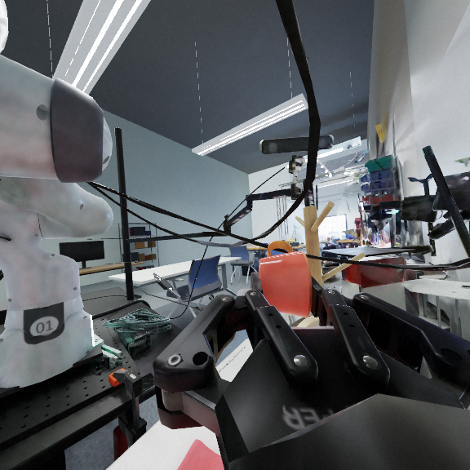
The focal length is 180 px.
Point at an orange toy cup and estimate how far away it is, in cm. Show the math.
Position in the image: (295, 283)
Endpoints: (260, 279), (311, 279)
Apparent size = 311 - 260 = 51 px
True size: about 4.0 cm
Depth = focal length * true size / apparent size = 180 * 4.0 / 51 = 14.1 cm
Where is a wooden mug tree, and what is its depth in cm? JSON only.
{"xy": [311, 217], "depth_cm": 31.3}
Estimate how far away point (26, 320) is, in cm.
35.4
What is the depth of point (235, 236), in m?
0.257
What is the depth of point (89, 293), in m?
1.183
